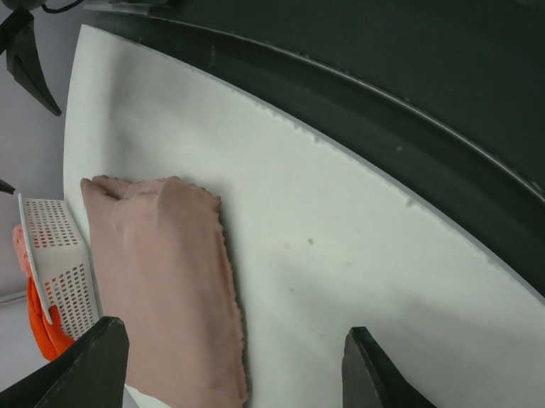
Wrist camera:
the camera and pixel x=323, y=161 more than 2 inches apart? Yes.
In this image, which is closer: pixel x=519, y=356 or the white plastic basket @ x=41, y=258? pixel x=519, y=356
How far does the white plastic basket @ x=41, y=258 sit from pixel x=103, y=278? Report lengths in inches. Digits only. 6.8
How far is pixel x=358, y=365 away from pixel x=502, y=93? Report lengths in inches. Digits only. 3.8
